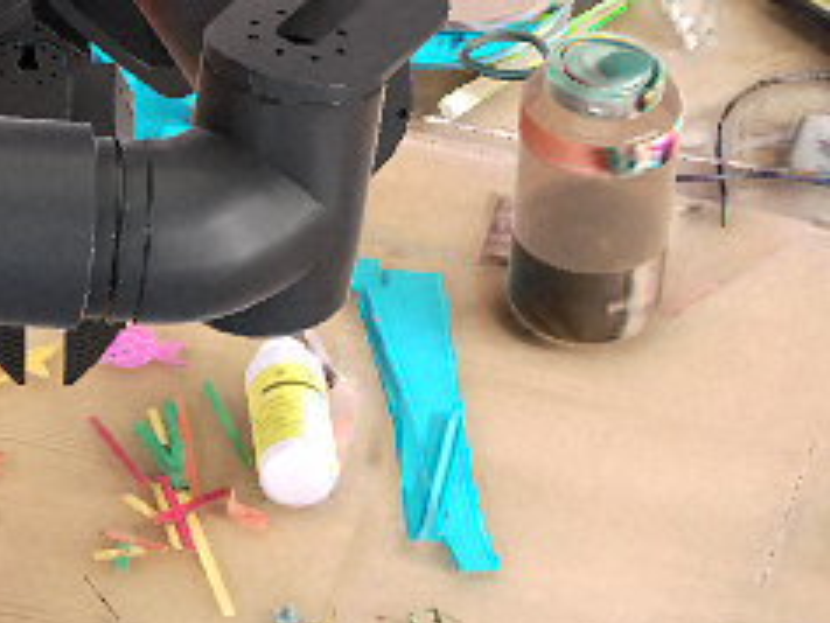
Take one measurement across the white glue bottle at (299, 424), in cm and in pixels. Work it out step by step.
True size ~ 3.8 cm
Edge pixels: (252, 431), (329, 420)
Apparent size = sqrt((329 - 252)**2 + (431 - 420)**2) = 78 px
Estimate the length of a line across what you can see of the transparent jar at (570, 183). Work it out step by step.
True size ~ 16.0 cm
Edge pixels: (570, 35), (570, 342)
Apparent size = 342 - 35 = 307 px
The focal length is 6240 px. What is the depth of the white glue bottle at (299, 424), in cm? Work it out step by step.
Distance from the camera = focal length * true size / apparent size = 6240 * 3.8 / 78 = 304.0 cm
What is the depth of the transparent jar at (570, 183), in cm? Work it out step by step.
Distance from the camera = focal length * true size / apparent size = 6240 * 16.0 / 307 = 325.2 cm
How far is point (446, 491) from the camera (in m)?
3.08
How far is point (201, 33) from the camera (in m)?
2.68
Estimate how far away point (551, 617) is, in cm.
301.5
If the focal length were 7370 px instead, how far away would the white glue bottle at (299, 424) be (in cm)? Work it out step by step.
Distance from the camera = focal length * true size / apparent size = 7370 * 3.8 / 78 = 359.1 cm
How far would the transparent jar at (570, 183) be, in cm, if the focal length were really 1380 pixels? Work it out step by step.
Distance from the camera = focal length * true size / apparent size = 1380 * 16.0 / 307 = 71.9 cm
